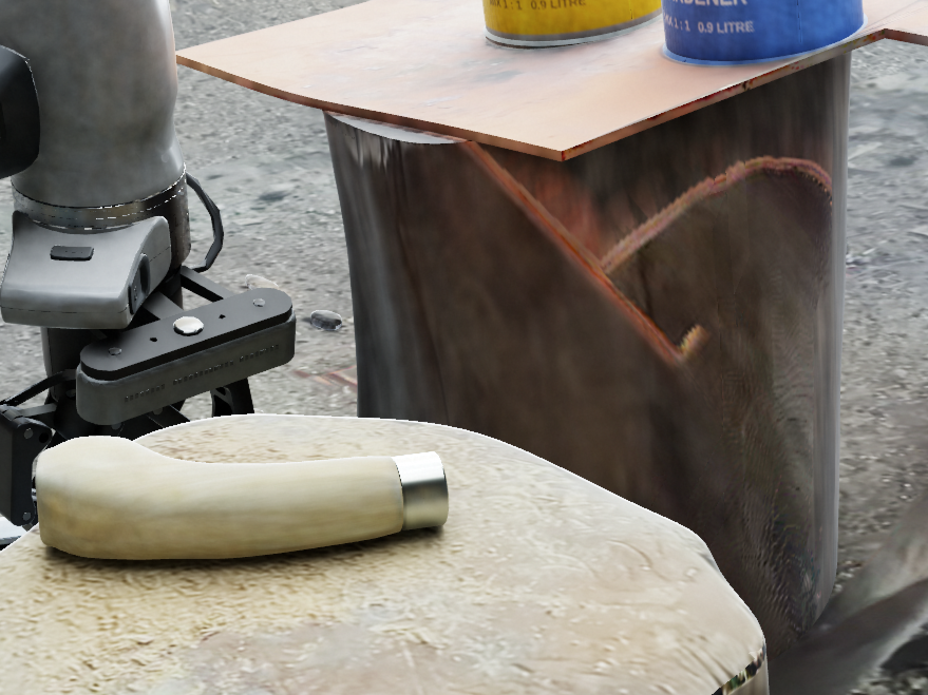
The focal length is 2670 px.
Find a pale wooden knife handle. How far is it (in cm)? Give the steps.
Pixel: (84, 499)
Endpoints: (36, 495), (448, 509)
Apparent size = √((448 - 36)² + (509 - 495)²) = 412 px
Real size ≈ 16.6 cm
Distance = focal length · real size / apparent size = 2670 · 16.6 / 412 = 107.6 cm
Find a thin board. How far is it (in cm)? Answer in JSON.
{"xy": [441, 47], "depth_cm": 139.0}
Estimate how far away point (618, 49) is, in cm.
132.1
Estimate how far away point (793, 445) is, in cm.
133.0
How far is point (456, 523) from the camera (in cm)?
109.9
